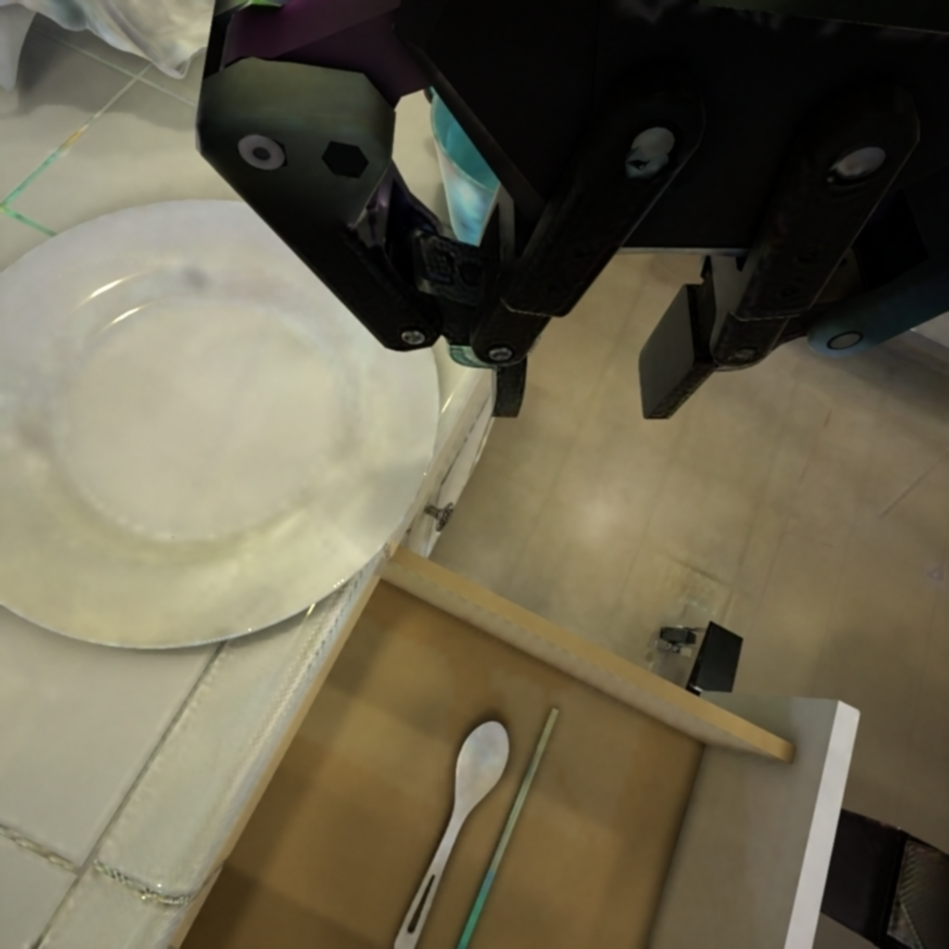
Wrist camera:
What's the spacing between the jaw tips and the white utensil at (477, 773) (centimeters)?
about 33.9 cm
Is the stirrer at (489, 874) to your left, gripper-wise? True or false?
true
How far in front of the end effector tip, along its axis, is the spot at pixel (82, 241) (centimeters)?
about 7.3 cm
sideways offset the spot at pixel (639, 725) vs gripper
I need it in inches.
right: 4.0 in
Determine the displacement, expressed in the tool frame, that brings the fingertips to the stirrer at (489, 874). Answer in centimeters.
left: 1.5 cm, down: 22.1 cm, forward: 29.5 cm
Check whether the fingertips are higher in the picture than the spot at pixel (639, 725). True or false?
true
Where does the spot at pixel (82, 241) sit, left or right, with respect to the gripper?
left
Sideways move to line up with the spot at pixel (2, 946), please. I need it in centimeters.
left: 19.6 cm
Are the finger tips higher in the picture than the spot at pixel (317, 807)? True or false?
true
